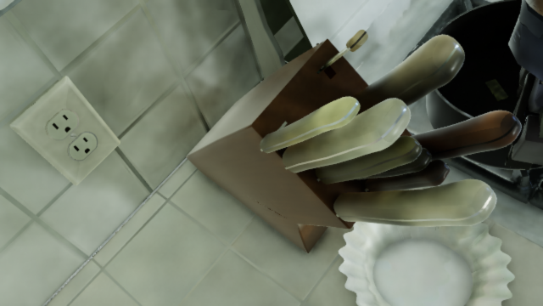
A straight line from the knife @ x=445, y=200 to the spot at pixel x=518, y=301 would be 10.9 in long.
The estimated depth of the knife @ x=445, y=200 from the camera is 11.0 in.
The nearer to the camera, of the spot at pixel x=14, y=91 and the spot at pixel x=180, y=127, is the spot at pixel x=14, y=91.
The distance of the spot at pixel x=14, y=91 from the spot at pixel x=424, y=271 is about 17.0 in.
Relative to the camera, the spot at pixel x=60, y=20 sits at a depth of 17.7 in.
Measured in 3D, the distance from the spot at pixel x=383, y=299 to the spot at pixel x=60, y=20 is 16.0 in.
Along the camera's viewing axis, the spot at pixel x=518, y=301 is 19.1 in out.
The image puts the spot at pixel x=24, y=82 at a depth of 17.7 in.
